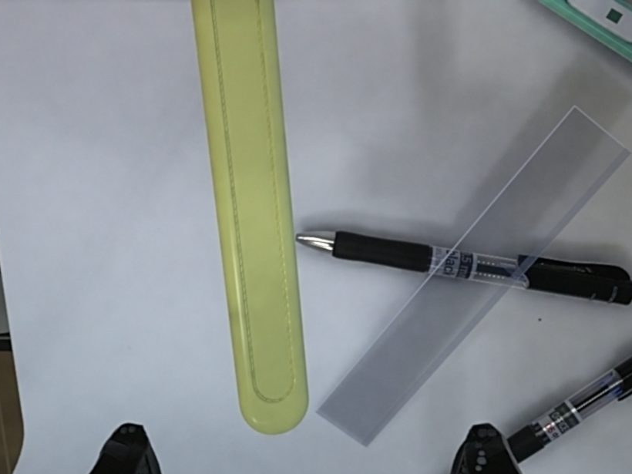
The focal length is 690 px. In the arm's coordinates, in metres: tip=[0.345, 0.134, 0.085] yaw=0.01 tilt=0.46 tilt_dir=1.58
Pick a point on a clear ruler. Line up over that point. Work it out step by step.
Clear ruler: at (577, 144)
Where the gripper would land: (319, 265)
Error right in the picture ≈ 0.095 m
Error up in the picture ≈ 0.049 m
Picture right, in the arm's axes = (cos(yaw), sin(yaw)) = (cos(0.01), sin(0.01)) = (1.000, 0.010)
Picture up, in the arm's axes = (-sin(yaw), cos(yaw)) = (-0.010, 1.000)
Move = error right · picture right + error up · picture up = 0.095 · (1.000, 0.010) + 0.049 · (-0.010, 1.000) = (0.095, 0.050) m
Target = tip + move = (0.345, 0.134) + (0.095, 0.050) = (0.440, 0.184) m
Length of the move = √(0.095² + 0.050²) = 0.107 m
Lined up already (within 0.02 m)? 0.107 ≥ 0.02, so no
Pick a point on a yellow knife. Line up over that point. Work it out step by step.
Yellow knife: at (244, 151)
Where the gripper would land: (319, 265)
Error right in the picture ≈ -0.012 m
Error up in the picture ≈ 0.049 m
Picture right, in the arm's axes = (cos(yaw), sin(yaw)) = (cos(0.01), sin(0.01)) = (1.000, 0.010)
Picture up, in the arm's axes = (-sin(yaw), cos(yaw)) = (-0.010, 1.000)
Move = error right · picture right + error up · picture up = -0.012 · (1.000, 0.010) + 0.049 · (-0.010, 1.000) = (-0.012, 0.049) m
Target = tip + move = (0.345, 0.134) + (-0.012, 0.049) = (0.333, 0.183) m
Length of the move = √((-0.012)² + 0.049²) = 0.050 m
Lined up already (within 0.02 m)? 0.050 ≥ 0.02, so no
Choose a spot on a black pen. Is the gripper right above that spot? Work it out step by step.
Black pen: at (551, 424)
Where the gripper would land: (319, 265)
Error right in the picture ≈ 0.097 m
Error up in the picture ≈ -0.066 m
Picture right, in the arm's axes = (cos(yaw), sin(yaw)) = (cos(0.01), sin(0.01)) = (1.000, 0.010)
Picture up, in the arm's axes = (-sin(yaw), cos(yaw)) = (-0.010, 1.000)
Move = error right · picture right + error up · picture up = 0.097 · (1.000, 0.010) + (-0.066) · (-0.010, 1.000) = (0.098, -0.065) m
Target = tip + move = (0.345, 0.134) + (0.098, -0.065) = (0.443, 0.069) m
Length of the move = √(0.098² + (-0.065)²) = 0.118 m
Lined up (within 0.02 m)? 0.118 ≥ 0.02, so no
